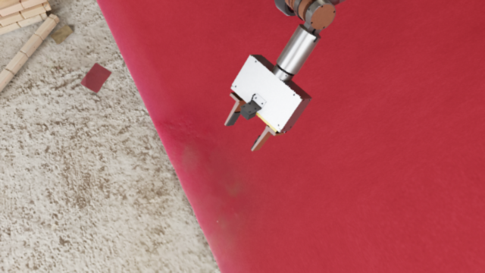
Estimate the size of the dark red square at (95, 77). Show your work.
Real size ≈ 8.5 cm
Edges: (88, 88), (103, 66)
Apparent size = √((103 − 88)² + (88 − 66)²) = 27 px
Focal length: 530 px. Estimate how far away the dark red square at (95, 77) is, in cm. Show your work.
Distance = focal length × real size ÷ apparent size = 530 × 8.5 ÷ 27 = 166.9 cm
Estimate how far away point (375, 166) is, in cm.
140.2
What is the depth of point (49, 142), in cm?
150.4
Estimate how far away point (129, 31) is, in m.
1.657
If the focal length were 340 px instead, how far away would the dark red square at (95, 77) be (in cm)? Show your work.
Distance = focal length × real size ÷ apparent size = 340 × 8.5 ÷ 27 = 107.0 cm
